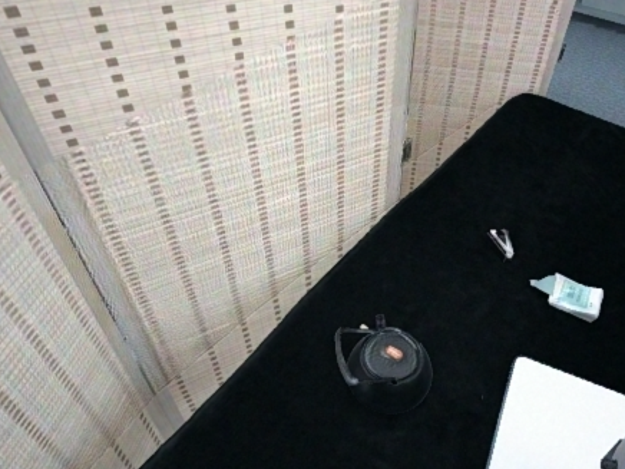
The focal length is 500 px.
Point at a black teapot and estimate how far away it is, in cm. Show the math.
Position in the image: (389, 352)
Opposite edges: (364, 353), (418, 357)
Span in the image = sqrt((418 - 364)^2 + (357 - 353)^2) = 54 px
Real span ≈ 6.7 cm
Distance from the camera = focal length * real span / span in the image = 500 * 6.7 / 54 = 62.0 cm
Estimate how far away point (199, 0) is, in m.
0.521
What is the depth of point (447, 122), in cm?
130.9
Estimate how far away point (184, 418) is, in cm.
97.4
